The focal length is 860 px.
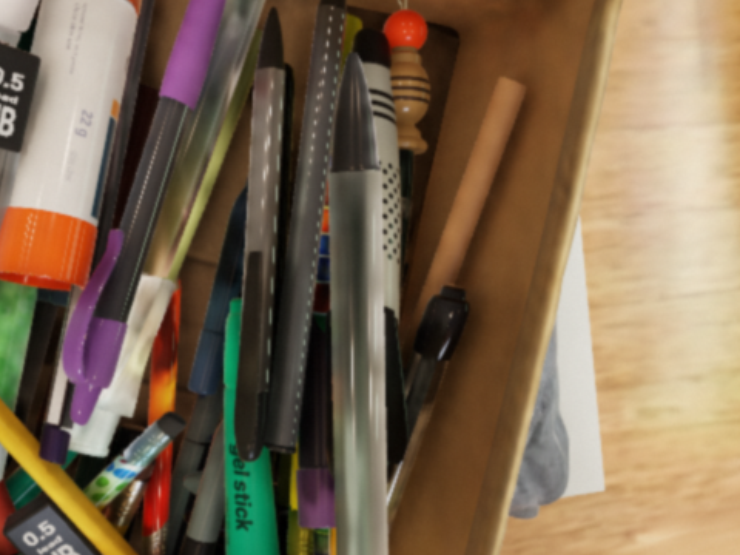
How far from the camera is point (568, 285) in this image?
36.57 inches

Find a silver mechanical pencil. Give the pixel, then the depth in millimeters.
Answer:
[353,282], 138 millimeters

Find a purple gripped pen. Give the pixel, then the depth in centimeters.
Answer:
(87, 327), 21.6 centimeters

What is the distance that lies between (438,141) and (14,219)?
0.440 feet

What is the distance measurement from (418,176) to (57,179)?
0.393 feet

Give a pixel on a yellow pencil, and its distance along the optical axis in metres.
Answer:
(5, 427), 0.212 metres

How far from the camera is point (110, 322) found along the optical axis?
22.2cm

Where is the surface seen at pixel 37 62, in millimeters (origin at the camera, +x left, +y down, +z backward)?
(83, -53, -214)

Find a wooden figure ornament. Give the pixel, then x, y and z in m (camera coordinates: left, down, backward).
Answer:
(409, 90), at (-0.011, -0.054, -0.248)

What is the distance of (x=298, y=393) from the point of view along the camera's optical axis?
0.746ft

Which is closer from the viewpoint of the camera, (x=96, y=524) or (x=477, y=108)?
(x=96, y=524)

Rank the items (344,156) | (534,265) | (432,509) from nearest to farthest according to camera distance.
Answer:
(344,156) → (534,265) → (432,509)

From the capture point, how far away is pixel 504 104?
22.2 cm

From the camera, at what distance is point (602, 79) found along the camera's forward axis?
194 mm

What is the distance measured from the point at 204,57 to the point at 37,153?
0.168 feet

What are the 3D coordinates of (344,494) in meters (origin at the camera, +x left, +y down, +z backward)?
(0.004, 0.036, -0.141)

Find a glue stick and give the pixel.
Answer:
(63, 131)

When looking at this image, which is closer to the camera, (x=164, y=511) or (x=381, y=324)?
(x=381, y=324)

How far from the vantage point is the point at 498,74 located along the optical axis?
0.25 metres

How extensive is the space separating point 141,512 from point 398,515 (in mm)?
88

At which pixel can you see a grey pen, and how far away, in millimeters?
(265, 224), 230 millimeters

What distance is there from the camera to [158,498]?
254 mm

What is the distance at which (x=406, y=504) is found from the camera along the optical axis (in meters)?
0.24
